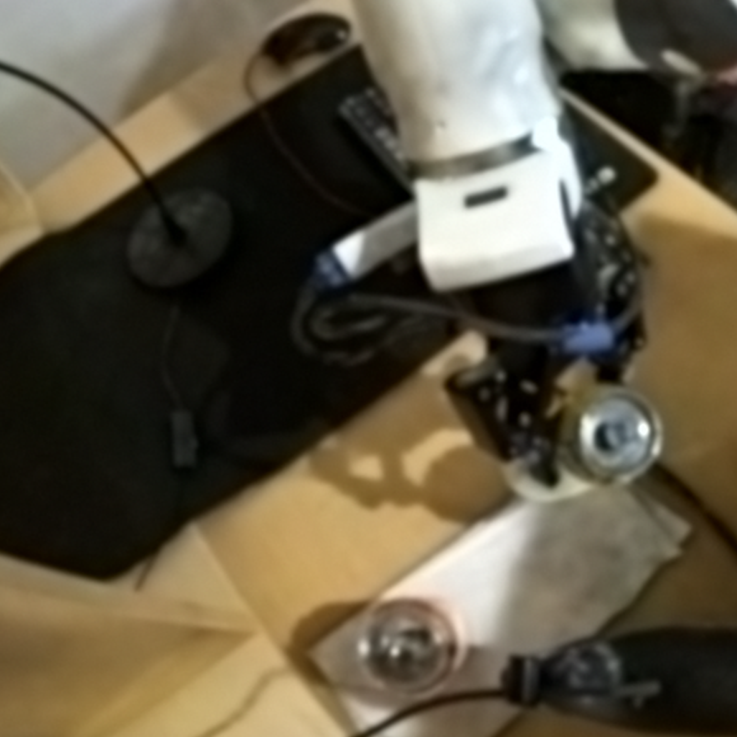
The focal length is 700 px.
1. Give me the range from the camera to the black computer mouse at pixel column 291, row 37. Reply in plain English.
803 millimeters, roughly.
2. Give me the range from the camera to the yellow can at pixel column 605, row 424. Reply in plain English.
401 millimeters, roughly.
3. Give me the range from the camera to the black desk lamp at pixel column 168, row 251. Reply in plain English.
715 millimeters, roughly.
